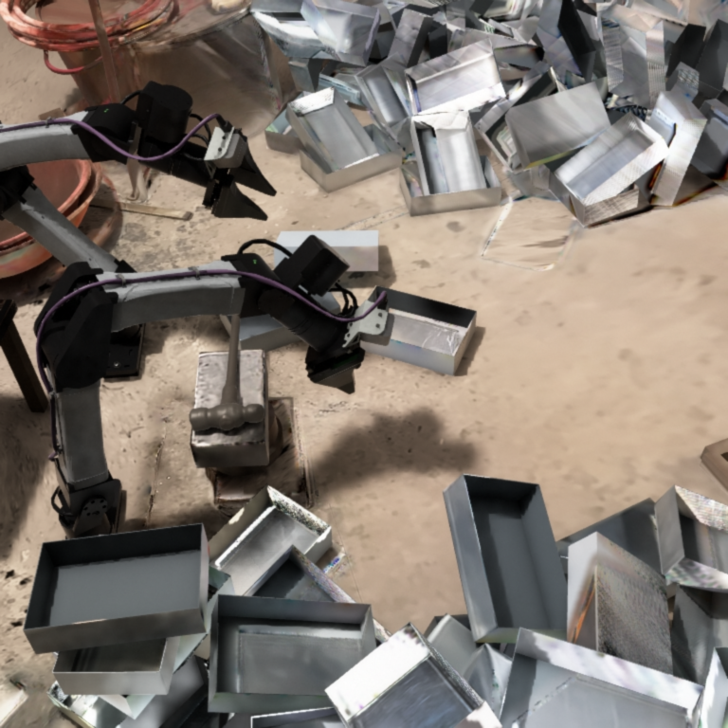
What's the distance from my viewpoint to the point at (x=124, y=309)? Measure in cm.
Answer: 102.1 centimeters
Give an estimate of the distance between the point at (x=274, y=639) and the point at (x=242, y=636). Measure in cm.
Answer: 4.2 centimeters
Distance between the point at (x=341, y=630) and the metal box at (x=626, y=41) please
Measure in cm.
Answer: 147.8 centimeters
How far is the metal box at (x=626, y=41) from me, looking through this camera? Measure in cm.
Answer: 193.3 centimeters
Let me know the depth of the point at (x=242, y=636). Measure in cm.
Answer: 109.5 centimeters
How far away from the viewer does the point at (x=413, y=177) sit? Measure in cm.
Answer: 194.7 centimeters
